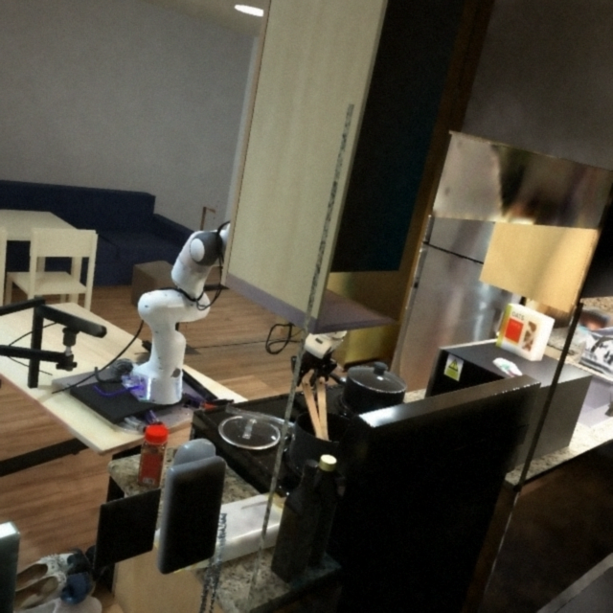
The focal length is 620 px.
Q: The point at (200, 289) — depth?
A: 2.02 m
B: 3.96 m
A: A
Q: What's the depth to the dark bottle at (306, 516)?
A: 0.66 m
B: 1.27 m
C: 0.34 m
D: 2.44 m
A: B
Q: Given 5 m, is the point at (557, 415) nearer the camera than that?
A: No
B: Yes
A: B
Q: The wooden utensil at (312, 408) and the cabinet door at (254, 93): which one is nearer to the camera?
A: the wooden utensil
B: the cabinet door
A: B
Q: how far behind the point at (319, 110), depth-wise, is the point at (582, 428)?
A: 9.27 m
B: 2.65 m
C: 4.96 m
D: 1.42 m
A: D
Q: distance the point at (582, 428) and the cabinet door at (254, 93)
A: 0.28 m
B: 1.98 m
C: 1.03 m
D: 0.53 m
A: B
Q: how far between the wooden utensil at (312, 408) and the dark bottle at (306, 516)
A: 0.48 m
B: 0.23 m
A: A
